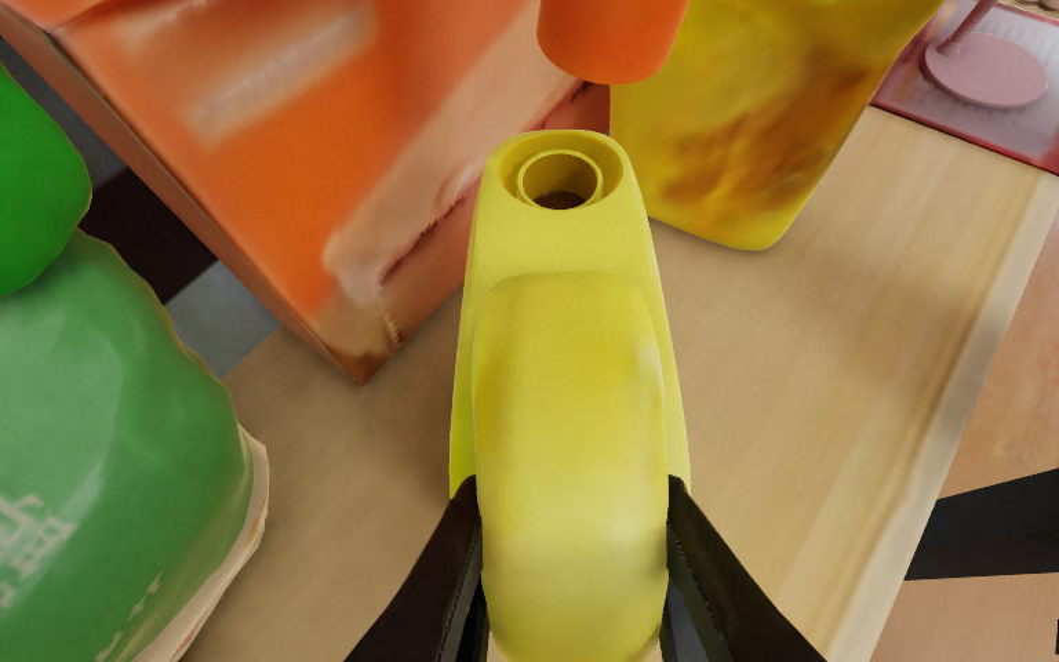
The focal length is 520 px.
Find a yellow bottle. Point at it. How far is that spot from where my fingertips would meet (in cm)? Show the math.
Where the fingertips would meet: at (569, 496), depth ≈ 10.0 cm
Yellow bottle: at (608, 408), depth ≈ 8.9 cm
Ahead = object depth − fingertip depth = 8.9 − 10.0 = -1.1 cm
Right of the fingertips ≈ 0.6 cm
Down from the fingertips ≈ -1.9 cm
Distance = √(ahead² + right² + down²) = √((-1.1)² + 0.6² + (-1.9)²) = 2.3 cm
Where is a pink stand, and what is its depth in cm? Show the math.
Pixel: (1000, 68)
Edges: (956, 30), (1012, 108)
Span in pixels = √((1012 − 956)² + (108 − 30)²) = 96 px
Real span ≈ 8.0 cm
Distance = focal length × real span ÷ span in pixels = 520 × 8.0 ÷ 96 = 43.3 cm
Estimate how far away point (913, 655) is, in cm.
84.3
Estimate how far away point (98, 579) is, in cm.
13.4
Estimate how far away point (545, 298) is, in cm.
12.1
